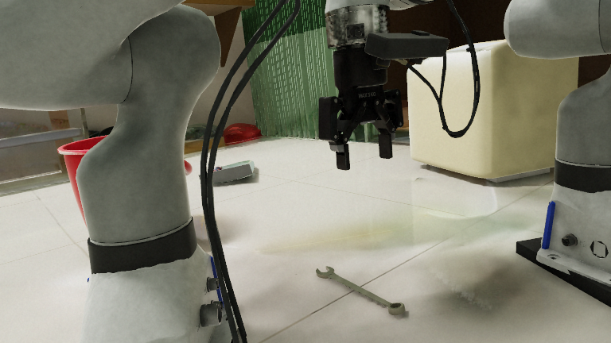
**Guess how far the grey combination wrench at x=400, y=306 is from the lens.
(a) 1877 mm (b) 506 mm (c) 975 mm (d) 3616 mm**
b

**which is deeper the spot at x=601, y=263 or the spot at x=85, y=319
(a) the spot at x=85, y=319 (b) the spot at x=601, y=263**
b

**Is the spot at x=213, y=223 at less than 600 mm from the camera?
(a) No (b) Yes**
b

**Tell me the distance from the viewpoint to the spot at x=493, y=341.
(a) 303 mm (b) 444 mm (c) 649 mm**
b

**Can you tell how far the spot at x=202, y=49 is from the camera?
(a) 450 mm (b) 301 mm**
a

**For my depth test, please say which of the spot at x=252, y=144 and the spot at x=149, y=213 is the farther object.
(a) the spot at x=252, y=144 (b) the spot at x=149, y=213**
a

